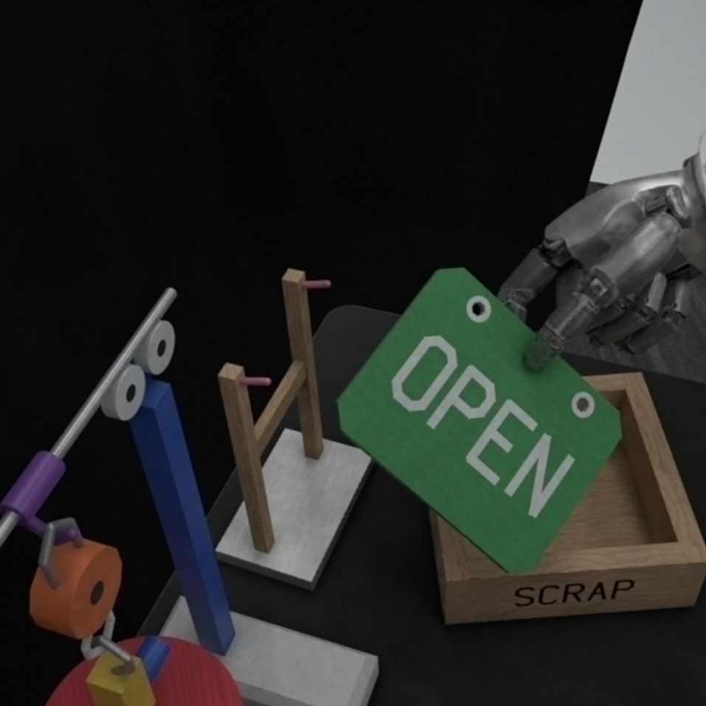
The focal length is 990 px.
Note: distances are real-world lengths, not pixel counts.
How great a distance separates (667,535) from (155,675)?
368mm

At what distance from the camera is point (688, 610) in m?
0.710

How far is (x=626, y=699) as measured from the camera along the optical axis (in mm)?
664

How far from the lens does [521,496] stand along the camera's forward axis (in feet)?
2.081

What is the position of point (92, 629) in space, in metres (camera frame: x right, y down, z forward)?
(-0.125, 0.132, 0.469)

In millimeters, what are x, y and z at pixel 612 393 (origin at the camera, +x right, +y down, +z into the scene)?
(204, 32, 788)

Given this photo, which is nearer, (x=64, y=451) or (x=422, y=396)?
(x=64, y=451)

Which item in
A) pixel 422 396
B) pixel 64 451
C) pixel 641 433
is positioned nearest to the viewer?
pixel 64 451

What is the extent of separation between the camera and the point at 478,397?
63.0 cm

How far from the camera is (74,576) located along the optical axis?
44.8 cm

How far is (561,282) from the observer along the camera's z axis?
2.211 feet

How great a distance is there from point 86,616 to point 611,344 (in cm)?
162.4

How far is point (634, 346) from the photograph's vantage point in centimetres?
66.5

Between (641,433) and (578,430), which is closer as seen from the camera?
(578,430)

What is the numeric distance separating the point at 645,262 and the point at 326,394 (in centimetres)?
35.4

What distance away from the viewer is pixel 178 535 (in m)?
0.569
